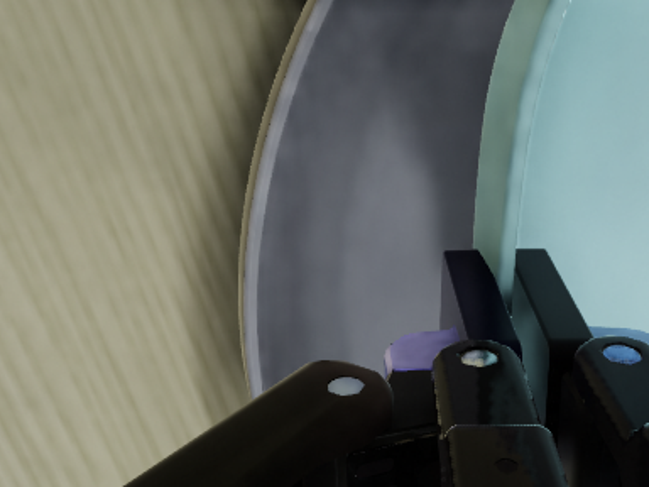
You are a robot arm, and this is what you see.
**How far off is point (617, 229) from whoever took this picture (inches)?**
Approximately 7.6 in.

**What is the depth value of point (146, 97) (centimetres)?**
Looks like 19.3 cm.

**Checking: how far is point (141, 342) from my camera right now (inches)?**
Point (141, 342) sits about 8.3 in away.

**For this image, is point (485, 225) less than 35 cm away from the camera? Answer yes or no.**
yes

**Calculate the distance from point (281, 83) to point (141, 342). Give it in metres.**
The distance is about 0.066 m.

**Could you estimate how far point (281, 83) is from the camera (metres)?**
That's 0.185 m.

